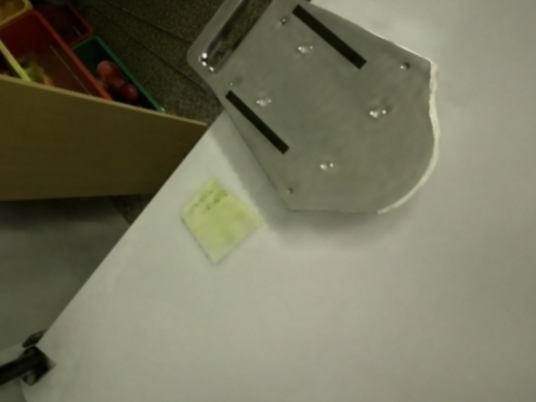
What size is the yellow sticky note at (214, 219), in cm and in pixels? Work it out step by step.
Real span ≈ 7.7 cm
Edges: (193, 198), (238, 243)
Span in pixels = √((238 − 193)² + (243 − 198)²) = 64 px
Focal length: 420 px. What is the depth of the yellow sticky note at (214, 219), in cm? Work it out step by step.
Distance = focal length × real span ÷ span in pixels = 420 × 7.7 ÷ 64 = 50.5 cm
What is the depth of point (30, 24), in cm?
107.1
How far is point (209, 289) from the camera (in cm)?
49.5
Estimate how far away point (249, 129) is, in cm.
44.7
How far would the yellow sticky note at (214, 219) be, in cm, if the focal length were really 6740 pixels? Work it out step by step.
Distance = focal length × real span ÷ span in pixels = 6740 × 7.7 ÷ 64 = 810.9 cm
